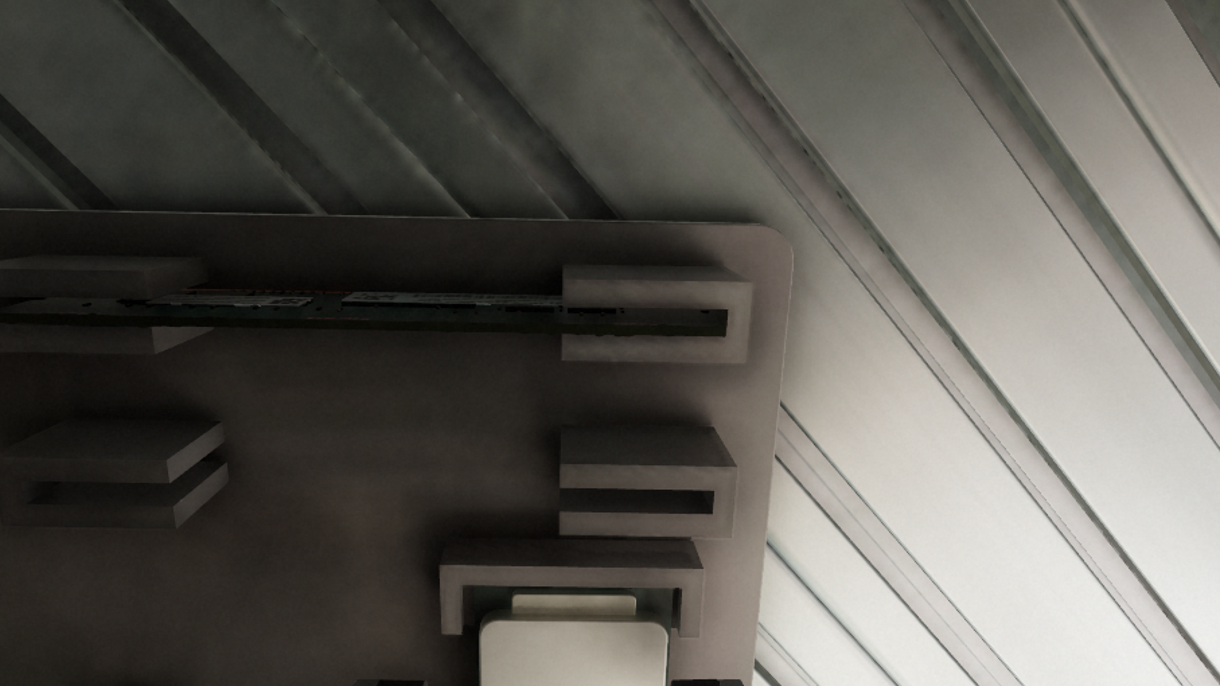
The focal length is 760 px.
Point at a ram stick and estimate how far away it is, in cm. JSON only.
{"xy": [447, 314], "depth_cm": 14.3}
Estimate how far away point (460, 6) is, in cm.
15.5
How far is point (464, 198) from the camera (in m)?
0.165
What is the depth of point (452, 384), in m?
0.169
